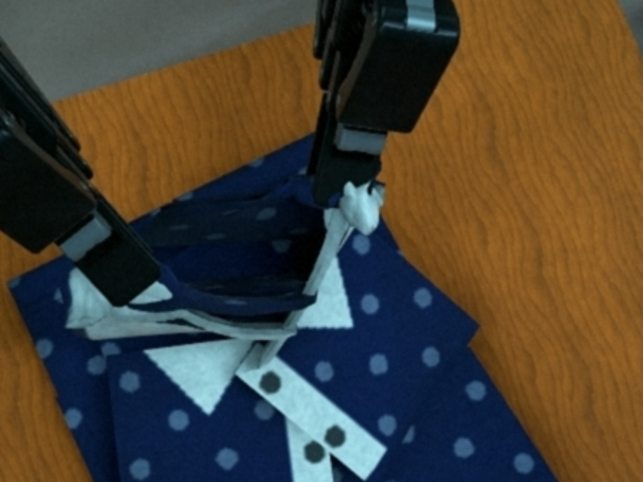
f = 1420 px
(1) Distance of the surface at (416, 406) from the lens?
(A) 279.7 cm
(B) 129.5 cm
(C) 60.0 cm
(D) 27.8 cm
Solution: (C) 60.0 cm
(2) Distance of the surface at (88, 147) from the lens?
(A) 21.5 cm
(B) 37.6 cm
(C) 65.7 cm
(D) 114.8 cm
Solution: (C) 65.7 cm
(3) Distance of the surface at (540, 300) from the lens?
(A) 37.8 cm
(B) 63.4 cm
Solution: (B) 63.4 cm
